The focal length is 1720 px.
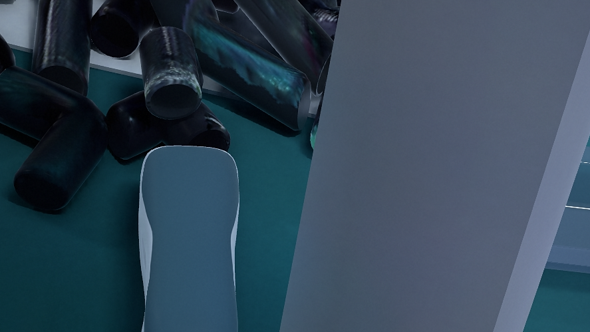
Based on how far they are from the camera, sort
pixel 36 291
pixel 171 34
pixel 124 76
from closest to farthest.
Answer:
pixel 36 291
pixel 171 34
pixel 124 76

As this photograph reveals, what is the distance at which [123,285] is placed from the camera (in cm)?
62.5

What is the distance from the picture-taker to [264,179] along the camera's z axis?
2.216ft

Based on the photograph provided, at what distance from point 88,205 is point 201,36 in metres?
0.09

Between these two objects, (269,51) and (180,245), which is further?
(269,51)

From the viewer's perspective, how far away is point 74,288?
622 mm

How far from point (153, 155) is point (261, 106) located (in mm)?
78

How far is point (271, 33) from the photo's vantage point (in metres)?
0.70

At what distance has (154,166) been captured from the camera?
2.023 ft

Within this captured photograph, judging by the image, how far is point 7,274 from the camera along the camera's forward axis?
2.045ft

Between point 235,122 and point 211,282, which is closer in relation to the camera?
point 211,282

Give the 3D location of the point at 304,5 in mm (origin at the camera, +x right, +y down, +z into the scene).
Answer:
(4, -67, 722)

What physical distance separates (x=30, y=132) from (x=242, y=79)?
0.284ft

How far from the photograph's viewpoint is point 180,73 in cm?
64.9

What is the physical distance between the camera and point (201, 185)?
60.7 cm

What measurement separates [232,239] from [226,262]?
0.01 metres

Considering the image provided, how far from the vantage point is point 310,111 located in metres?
0.70

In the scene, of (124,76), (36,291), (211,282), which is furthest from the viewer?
(124,76)

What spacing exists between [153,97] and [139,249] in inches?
2.44

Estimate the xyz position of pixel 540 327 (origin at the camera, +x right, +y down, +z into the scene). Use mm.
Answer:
(90, 59, 630)

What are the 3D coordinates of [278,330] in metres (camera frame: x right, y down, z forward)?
(-0.006, 0.059, 0.616)

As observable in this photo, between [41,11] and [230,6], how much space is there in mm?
82

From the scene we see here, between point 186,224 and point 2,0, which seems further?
point 2,0
